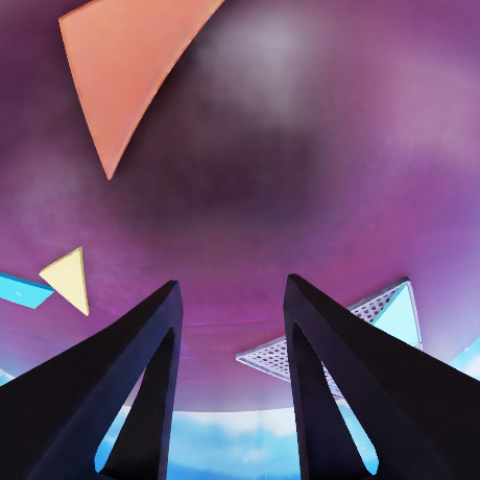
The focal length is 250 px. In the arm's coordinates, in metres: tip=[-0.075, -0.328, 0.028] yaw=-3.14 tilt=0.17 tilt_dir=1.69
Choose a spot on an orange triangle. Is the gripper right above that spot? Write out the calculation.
Orange triangle: pixel (144, 29)
Spot straight below the gripper: (231, 222)
Error right in the picture ≈ -0.027 m
Error up in the picture ≈ 0.079 m
Picture right, in the arm's axes = (cos(yaw), sin(yaw)) = (cos(-3.14), sin(-3.14)) = (-1.000, -0.002)
Picture up, in the arm's axes = (-sin(yaw), cos(yaw)) = (0.002, -1.000)
Move = error right * picture right + error up * picture up = -0.027 * (-1.000, -0.002) + 0.079 * (0.002, -1.000) = (0.027, -0.079) m
Goal = tip + move = (-0.075, -0.328) + (0.027, -0.079) = (-0.048, -0.407) m
Distance to move = sqrt(0.027^2 + (-0.079)^2) = 0.083 m
Lined up (within 0.02 m)? 0.083 >= 0.02, so no
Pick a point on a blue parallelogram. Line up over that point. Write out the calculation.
Blue parallelogram: pixel (33, 291)
Spot straight below the gripper: (231, 222)
Error right in the picture ≈ -0.142 m
Error up in the picture ≈ -0.053 m
Picture right, in the arm's axes = (cos(yaw), sin(yaw)) = (cos(-3.14), sin(-3.14)) = (-1.000, -0.002)
Picture up, in the arm's axes = (-sin(yaw), cos(yaw)) = (0.002, -1.000)
Move = error right * picture right + error up * picture up = -0.142 * (-1.000, -0.002) + (-0.053) * (0.002, -1.000) = (0.142, 0.053) m
Goal = tip + move = (-0.075, -0.328) + (0.142, 0.053) = (0.067, -0.275) m
Distance to move = sqrt(0.142^2 + 0.053^2) = 0.152 m
Lined up to begin with (within 0.02 m)? 0.152 >= 0.02, so no
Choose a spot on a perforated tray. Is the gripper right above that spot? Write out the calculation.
Perforated tray: pixel (267, 367)
Spot straight below the gripper: (231, 222)
Error right in the picture ≈ 0.034 m
Error up in the picture ≈ -0.166 m
Picture right, in the arm's axes = (cos(yaw), sin(yaw)) = (cos(-3.14), sin(-3.14)) = (-1.000, -0.002)
Picture up, in the arm's axes = (-sin(yaw), cos(yaw)) = (0.002, -1.000)
Move = error right * picture right + error up * picture up = 0.034 * (-1.000, -0.002) + (-0.166) * (0.002, -1.000) = (-0.034, 0.166) m
Goal = tip + move = (-0.075, -0.328) + (-0.034, 0.166) = (-0.109, -0.162) m
Distance to move = sqrt((-0.034)^2 + 0.166^2) = 0.169 m
Lined up (within 0.02 m)? 0.169 >= 0.02, so no
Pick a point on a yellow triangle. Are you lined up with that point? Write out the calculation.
Yellow triangle: pixel (56, 277)
Spot straight below the gripper: (231, 222)
Error right in the picture ≈ -0.108 m
Error up in the picture ≈ -0.035 m
Picture right, in the arm's axes = (cos(yaw), sin(yaw)) = (cos(-3.14), sin(-3.14)) = (-1.000, -0.002)
Picture up, in the arm's axes = (-sin(yaw), cos(yaw)) = (0.002, -1.000)
Move = error right * picture right + error up * picture up = -0.108 * (-1.000, -0.002) + (-0.035) * (0.002, -1.000) = (0.108, 0.035) m
Goal = tip + move = (-0.075, -0.328) + (0.108, 0.035) = (0.033, -0.293) m
Distance to move = sqrt(0.108^2 + 0.035^2) = 0.114 m
Lined up (within 0.02 m)? 0.114 >= 0.02, so no
